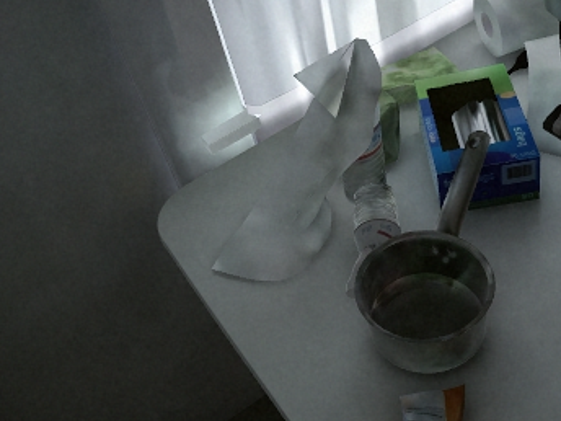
<question>So how far away from us is the metal pot seen at (x=439, y=307) in this picture? No need to be exact.</question>
<answer>86 centimetres.</answer>
<question>Which is farther from the spot the photo was taken from, the translucent sheet seen at (x=310, y=175) or the spot at (x=413, y=410)?</question>
<answer>The translucent sheet seen at (x=310, y=175).</answer>
<question>Which is nearest the camera out of the spot at (x=509, y=49) and the spot at (x=442, y=247)?</question>
<answer>The spot at (x=442, y=247).</answer>
<question>distance camera the spot at (x=353, y=346)
No need to be exact.</question>
<answer>85 centimetres.</answer>
<question>Camera-to-spot at (x=364, y=46) range? No need to be exact.</question>
<answer>84 centimetres.</answer>
